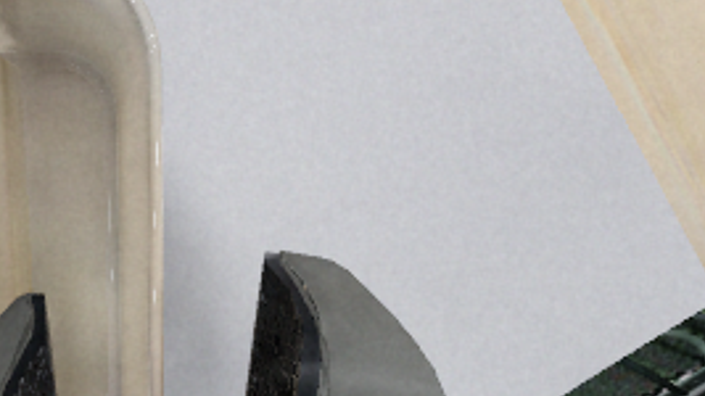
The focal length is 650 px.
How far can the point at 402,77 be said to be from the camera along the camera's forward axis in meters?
0.23

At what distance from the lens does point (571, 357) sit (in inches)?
9.89

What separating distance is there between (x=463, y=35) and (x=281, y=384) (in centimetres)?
15.5

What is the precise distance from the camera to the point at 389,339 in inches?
3.55

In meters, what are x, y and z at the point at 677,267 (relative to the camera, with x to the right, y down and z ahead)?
(0.105, 0.026, 0.259)

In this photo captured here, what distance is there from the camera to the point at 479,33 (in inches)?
9.08

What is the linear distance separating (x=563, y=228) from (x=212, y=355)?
0.12 meters

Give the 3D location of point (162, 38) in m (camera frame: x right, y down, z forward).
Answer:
(-0.059, -0.050, 0.201)

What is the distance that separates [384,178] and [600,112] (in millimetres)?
72

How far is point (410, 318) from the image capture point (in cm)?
23.3

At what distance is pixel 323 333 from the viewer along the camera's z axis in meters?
0.09

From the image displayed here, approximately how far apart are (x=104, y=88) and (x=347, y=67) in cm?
7.7

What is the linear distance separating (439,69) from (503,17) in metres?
0.02

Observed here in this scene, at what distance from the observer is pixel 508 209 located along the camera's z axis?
23.9 cm

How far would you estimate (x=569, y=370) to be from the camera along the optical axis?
9.90 inches

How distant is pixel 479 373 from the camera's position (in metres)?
0.24

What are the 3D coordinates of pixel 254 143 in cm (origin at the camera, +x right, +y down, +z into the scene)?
(-3.2, -1.7, 21.2)
